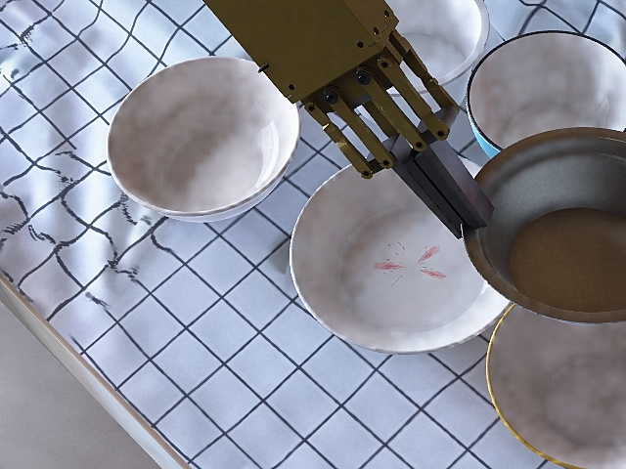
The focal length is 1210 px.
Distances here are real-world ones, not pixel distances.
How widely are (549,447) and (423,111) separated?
25.6 centimetres

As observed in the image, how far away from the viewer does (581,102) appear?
40.73 inches

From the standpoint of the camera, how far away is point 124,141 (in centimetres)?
104.3

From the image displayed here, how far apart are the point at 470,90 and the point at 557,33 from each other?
9.1 cm

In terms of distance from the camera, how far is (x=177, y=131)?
1.079 meters

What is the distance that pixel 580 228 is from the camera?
87.6cm

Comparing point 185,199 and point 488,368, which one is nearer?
point 488,368

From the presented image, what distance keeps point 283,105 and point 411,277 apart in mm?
191

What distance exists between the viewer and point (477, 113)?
3.318 ft

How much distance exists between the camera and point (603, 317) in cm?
76.6

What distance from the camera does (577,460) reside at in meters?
0.833

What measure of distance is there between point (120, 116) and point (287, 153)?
0.489 ft

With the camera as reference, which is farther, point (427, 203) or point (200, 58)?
point (200, 58)

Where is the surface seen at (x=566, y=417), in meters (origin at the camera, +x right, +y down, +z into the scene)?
(0.187, 0.135, 0.889)

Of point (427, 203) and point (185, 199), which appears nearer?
point (427, 203)

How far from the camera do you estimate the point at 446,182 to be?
80.8 centimetres

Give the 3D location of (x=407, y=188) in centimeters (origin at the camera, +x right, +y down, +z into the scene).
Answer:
(7.9, -3.9, 100.8)
